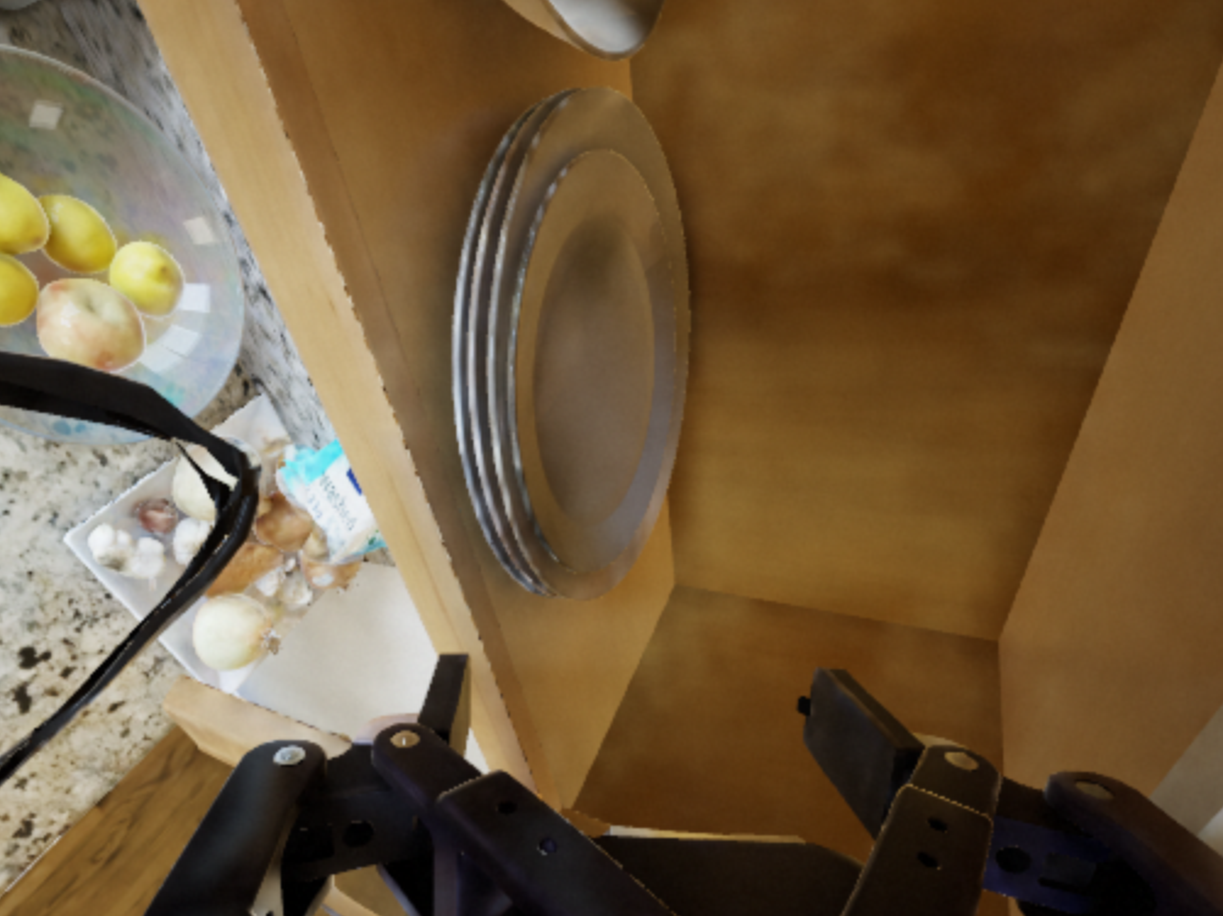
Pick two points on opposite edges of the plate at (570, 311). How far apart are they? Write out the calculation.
Real size ~ 21.3 cm
Edges: (591, 152), (591, 573)
Apparent size = 573 - 152 = 421 px
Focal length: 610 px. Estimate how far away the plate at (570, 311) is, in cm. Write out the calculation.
Distance = focal length * real size / apparent size = 610 * 21.3 / 421 = 30.9 cm
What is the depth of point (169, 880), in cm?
7.7
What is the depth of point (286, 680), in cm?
150.6
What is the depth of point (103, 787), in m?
0.674
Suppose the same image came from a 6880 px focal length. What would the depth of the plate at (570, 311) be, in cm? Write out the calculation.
Distance = focal length * real size / apparent size = 6880 * 21.3 / 421 = 348.1 cm
